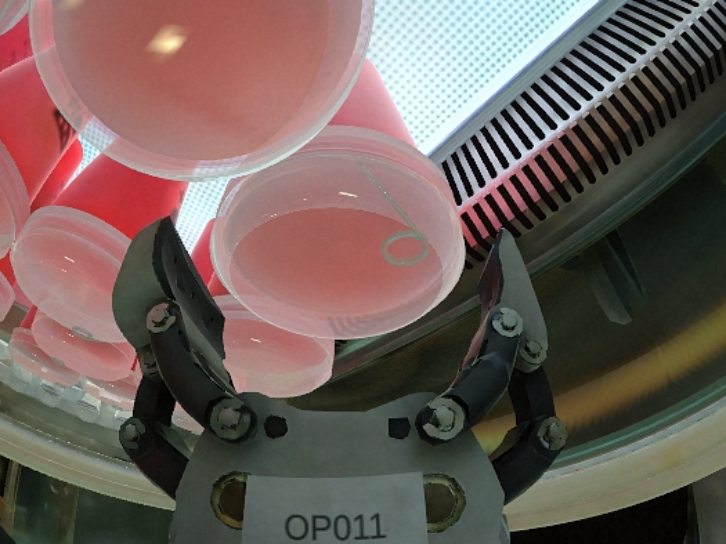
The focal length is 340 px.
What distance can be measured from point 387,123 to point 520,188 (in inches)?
5.63

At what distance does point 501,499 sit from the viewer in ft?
0.186

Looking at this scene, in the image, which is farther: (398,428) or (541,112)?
(541,112)

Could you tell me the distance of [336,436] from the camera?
0.066 m

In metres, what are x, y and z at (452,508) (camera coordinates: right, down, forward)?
(0.019, 0.048, 0.056)

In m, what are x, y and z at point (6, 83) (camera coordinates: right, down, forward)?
(-0.174, -0.089, 0.081)

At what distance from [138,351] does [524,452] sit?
4.21 inches

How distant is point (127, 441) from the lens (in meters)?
0.066

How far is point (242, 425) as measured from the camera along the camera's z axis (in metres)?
0.061

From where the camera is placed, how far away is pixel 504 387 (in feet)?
0.220

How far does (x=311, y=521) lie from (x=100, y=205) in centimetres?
15.7

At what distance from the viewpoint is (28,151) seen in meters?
0.099

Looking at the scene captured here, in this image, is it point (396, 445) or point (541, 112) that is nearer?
point (396, 445)

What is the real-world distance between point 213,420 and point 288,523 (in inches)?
1.03

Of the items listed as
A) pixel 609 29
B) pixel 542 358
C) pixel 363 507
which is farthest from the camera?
pixel 609 29

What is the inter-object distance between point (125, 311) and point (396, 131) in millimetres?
108

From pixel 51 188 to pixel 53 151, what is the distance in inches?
5.64

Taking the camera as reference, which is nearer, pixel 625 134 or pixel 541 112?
pixel 625 134

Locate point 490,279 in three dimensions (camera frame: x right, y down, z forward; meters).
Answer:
(0.043, 0.003, 0.110)

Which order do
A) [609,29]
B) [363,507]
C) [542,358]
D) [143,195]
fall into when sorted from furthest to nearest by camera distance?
[609,29] → [143,195] → [542,358] → [363,507]

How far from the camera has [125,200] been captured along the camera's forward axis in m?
0.139

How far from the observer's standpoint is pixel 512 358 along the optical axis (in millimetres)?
77

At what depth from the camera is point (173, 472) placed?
0.205 ft
